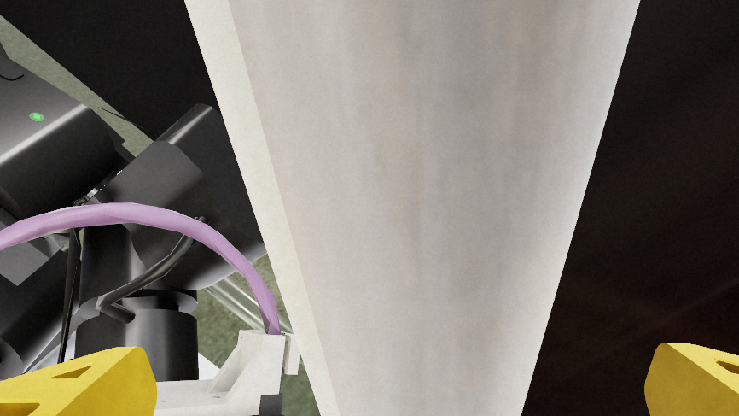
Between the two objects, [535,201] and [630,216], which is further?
[630,216]

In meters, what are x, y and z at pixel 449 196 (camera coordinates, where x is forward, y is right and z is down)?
(0.023, 0.004, -0.001)

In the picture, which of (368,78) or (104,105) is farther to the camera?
(104,105)

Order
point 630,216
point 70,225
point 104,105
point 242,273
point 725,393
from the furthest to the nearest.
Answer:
1. point 104,105
2. point 630,216
3. point 242,273
4. point 70,225
5. point 725,393

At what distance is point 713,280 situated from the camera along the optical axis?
0.886 meters

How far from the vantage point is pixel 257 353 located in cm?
18.4

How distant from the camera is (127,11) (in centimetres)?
99.7

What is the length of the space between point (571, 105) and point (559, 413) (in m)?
1.323

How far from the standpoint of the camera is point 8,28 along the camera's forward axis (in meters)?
1.468

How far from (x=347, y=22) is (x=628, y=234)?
0.990 metres

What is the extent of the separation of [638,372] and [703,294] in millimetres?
236

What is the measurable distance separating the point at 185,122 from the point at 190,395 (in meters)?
0.109

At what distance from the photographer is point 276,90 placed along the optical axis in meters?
0.022

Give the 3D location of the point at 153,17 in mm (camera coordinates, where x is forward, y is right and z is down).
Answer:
(984, -427, -375)

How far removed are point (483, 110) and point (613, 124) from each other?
89.5 centimetres

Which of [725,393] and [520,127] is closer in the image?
[520,127]

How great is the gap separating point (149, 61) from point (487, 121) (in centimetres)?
115.3

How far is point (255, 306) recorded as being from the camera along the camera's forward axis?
1.324m

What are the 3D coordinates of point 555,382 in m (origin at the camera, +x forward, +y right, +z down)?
(1.130, 0.430, 0.401)

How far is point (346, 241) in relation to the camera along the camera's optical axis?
27 millimetres

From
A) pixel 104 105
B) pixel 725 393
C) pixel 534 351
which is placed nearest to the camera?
pixel 534 351

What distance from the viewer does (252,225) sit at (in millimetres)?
210

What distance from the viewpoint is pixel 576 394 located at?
3.705 feet
